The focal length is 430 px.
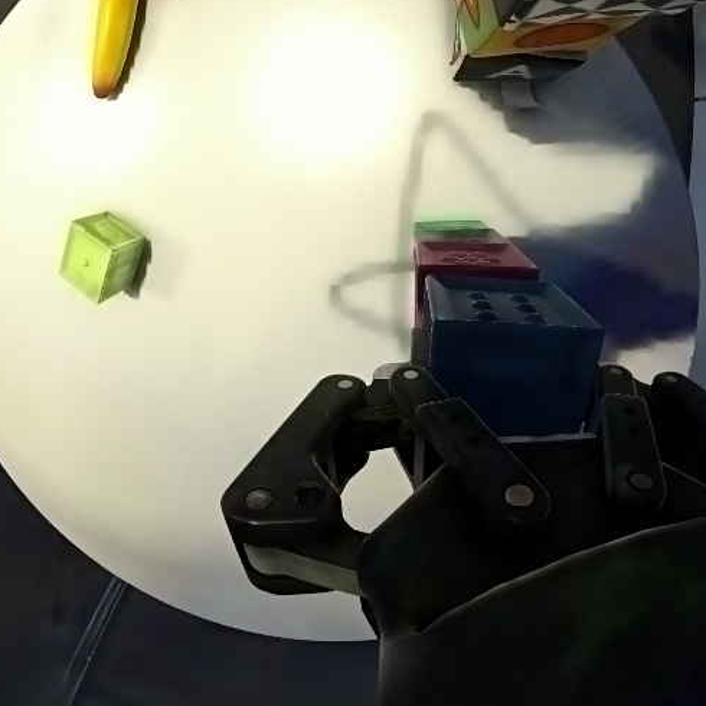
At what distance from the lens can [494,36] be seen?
0.155 metres

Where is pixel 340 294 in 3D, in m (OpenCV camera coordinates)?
(-0.010, -0.048, 0.354)

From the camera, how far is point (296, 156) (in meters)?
0.309

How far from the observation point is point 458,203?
0.310 m

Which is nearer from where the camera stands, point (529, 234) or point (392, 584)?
point (392, 584)

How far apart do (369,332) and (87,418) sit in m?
0.372

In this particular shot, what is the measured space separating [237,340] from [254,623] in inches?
20.61

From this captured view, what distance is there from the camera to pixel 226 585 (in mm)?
569

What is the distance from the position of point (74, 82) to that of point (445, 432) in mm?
449

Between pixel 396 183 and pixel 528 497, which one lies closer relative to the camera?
pixel 528 497

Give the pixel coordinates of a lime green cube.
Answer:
(90, 261)

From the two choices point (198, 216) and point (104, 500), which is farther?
point (104, 500)

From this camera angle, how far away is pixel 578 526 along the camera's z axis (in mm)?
68

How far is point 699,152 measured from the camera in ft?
2.532

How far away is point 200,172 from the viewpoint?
1.057 feet

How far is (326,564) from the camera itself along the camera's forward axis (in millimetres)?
74

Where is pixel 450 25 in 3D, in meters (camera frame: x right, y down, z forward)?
(0.064, -0.247, 0.249)

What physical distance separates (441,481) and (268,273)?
299mm
